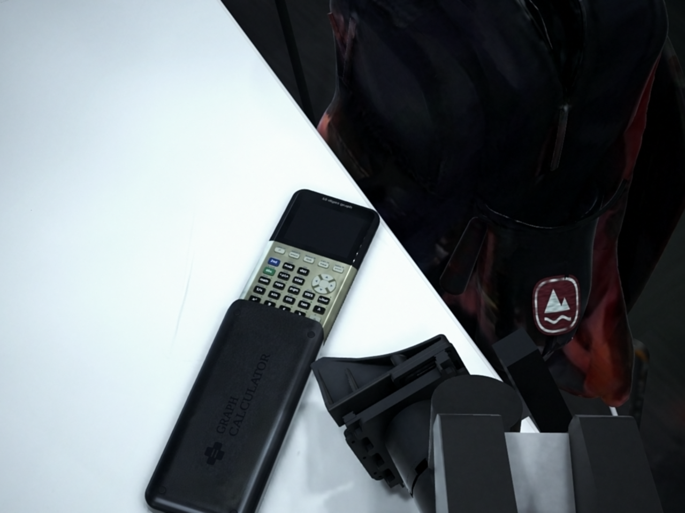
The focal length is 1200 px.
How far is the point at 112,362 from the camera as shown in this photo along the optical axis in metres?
0.985

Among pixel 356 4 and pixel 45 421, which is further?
pixel 356 4

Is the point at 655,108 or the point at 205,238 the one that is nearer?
the point at 205,238

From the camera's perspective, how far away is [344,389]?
0.890 metres

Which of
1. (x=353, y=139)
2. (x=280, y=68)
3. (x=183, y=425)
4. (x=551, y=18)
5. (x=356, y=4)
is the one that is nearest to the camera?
(x=183, y=425)

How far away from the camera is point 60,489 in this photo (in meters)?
0.918

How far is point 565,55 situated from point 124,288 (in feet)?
1.399

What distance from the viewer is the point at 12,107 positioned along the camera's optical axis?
1.149 metres

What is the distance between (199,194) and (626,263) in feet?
1.580

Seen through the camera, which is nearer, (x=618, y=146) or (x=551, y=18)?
(x=551, y=18)

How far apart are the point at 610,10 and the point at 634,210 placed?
0.297 m

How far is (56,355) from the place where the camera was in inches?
38.90

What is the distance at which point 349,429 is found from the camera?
867 millimetres

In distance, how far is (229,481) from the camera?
2.980 ft

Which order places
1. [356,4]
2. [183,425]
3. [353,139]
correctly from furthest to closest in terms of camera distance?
1. [353,139]
2. [356,4]
3. [183,425]

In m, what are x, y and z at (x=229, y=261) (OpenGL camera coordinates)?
(-0.099, -0.004, -1.047)

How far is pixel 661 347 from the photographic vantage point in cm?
186.7

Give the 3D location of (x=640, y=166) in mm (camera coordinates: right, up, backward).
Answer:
(299, 90, -1199)

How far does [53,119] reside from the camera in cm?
114.0

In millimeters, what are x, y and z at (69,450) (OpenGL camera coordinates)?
(-214, -152, -938)

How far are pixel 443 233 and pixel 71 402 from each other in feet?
1.307

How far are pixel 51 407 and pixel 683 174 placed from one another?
0.587 meters

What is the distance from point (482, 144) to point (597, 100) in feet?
0.352
